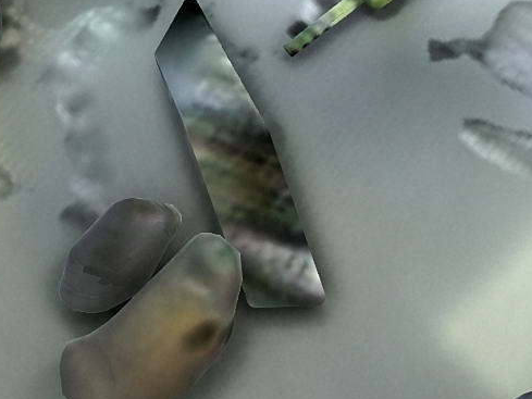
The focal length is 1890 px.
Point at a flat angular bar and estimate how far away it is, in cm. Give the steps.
Location: (208, 100)
Edges: (196, 172), (273, 144)
Size in the image = sqrt((273 - 196)**2 + (172 - 144)**2) = 82 px
Physical size ~ 3.1 cm
Distance from the camera = focal length * physical size / size in the image = 1890 * 3.1 / 82 = 71.5 cm
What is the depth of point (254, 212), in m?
0.694
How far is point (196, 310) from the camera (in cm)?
64.6
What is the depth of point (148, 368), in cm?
64.2
